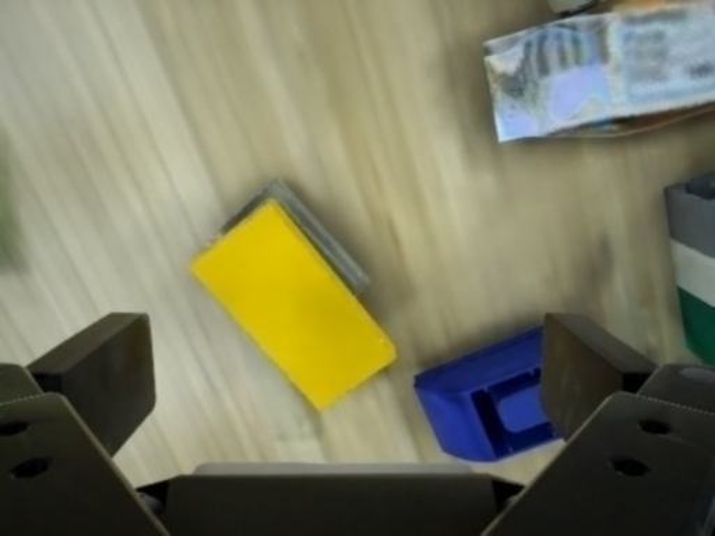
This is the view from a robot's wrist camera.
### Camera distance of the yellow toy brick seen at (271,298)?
6.8 inches

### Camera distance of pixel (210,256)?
6.6 inches

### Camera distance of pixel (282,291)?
6.8 inches

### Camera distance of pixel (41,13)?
6.8 inches

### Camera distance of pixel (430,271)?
8.0 inches

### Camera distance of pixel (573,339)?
4.1 inches

